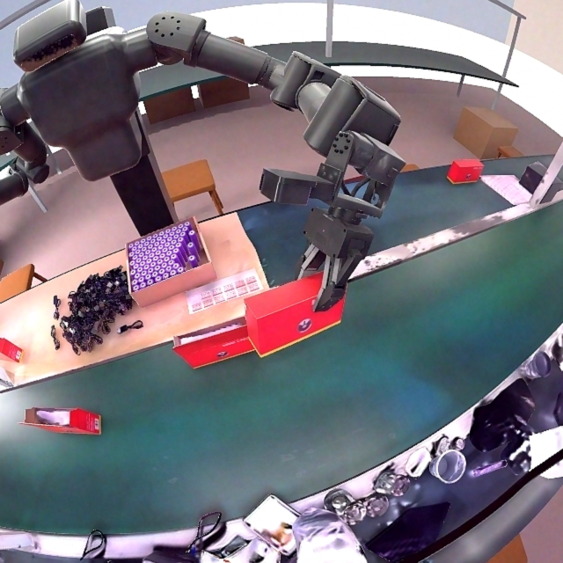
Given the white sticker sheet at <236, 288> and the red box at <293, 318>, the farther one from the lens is the white sticker sheet.
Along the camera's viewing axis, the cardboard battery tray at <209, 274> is 686 mm out.
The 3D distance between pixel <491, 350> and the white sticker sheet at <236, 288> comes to 658 mm.
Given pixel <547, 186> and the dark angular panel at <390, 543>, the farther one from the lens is pixel <547, 186>.
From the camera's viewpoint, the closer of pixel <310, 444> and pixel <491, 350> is pixel <310, 444>.
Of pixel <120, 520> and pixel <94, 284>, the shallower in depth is pixel <120, 520>.
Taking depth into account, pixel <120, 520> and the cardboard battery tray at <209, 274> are 615 mm apart.
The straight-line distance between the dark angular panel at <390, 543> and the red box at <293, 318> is 475 mm.
